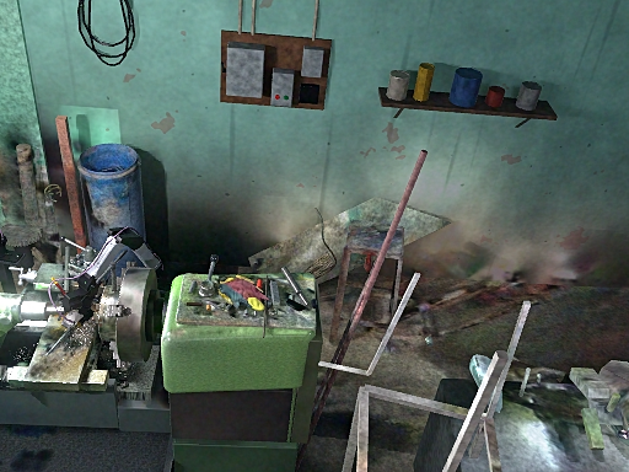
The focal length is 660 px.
- Quick check: how far is the spot at pixel (85, 189) from the lathe chuck at (122, 307)?
- 1.38 metres
- Quick check: how far is the reddish-brown beam at (80, 231) from the stool at (361, 232)?
- 1.67 metres
- Quick check: how far is the spot at pixel (258, 391) from the spot at pixel (65, 274)?
- 1.03 metres
